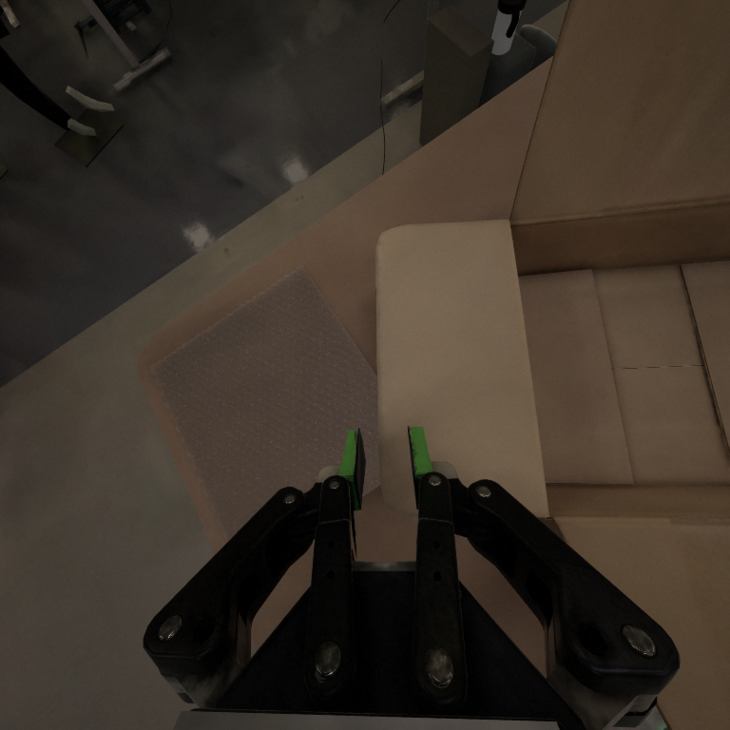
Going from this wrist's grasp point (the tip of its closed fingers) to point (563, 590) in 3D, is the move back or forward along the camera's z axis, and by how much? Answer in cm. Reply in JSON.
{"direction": "back", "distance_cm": 8.8}

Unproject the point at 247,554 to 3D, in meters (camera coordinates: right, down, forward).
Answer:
(-0.041, 0.065, 0.092)

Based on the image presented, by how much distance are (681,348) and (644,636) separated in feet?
1.232

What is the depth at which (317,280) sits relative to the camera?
373 mm

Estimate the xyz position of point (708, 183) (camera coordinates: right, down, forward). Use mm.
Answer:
(281, -148, 218)

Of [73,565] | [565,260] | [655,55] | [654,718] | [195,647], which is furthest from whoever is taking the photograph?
[73,565]

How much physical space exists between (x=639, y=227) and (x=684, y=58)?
0.399 feet

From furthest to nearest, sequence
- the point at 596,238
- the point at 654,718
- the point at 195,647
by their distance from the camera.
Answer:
the point at 654,718, the point at 596,238, the point at 195,647

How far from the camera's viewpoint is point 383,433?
0.204 meters

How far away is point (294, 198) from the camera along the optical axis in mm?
1491

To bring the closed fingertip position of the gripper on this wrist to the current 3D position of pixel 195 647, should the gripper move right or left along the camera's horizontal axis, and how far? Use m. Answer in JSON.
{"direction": "left", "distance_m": 0.057}

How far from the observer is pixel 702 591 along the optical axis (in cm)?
15.2

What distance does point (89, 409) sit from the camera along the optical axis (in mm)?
1406

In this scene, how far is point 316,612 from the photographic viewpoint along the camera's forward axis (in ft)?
0.233

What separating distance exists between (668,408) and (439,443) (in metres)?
0.281

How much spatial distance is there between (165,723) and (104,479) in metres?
1.038

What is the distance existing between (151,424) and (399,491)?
1.600 metres

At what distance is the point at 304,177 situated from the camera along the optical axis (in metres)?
1.508

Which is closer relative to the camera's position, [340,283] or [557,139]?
[557,139]

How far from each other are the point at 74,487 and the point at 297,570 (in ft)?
5.750

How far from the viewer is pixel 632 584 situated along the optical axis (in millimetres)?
159

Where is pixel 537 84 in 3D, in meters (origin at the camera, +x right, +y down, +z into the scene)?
(0.250, -0.407, 0.387)

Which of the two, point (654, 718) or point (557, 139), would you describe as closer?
point (557, 139)

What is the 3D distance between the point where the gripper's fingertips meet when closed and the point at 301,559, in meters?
0.246

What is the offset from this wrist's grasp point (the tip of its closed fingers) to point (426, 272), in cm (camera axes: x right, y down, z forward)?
(4.0, -12.5, 6.6)

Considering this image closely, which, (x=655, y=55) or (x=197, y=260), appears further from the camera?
(x=197, y=260)

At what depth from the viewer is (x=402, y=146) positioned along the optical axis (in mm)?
1461
